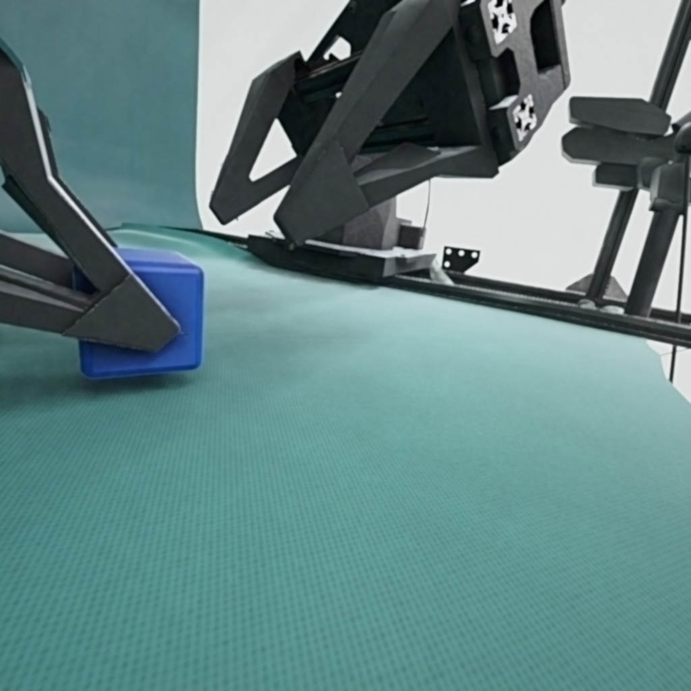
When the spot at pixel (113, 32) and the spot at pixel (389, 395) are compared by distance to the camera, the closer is the spot at pixel (389, 395).
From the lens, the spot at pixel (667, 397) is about 22.4 cm away.
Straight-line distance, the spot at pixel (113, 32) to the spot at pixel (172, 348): 69.2 cm.
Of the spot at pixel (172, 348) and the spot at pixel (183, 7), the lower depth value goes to the spot at pixel (172, 348).
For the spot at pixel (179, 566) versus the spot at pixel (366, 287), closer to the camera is the spot at pixel (179, 566).
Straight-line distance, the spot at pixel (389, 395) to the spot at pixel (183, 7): 82.4 cm.
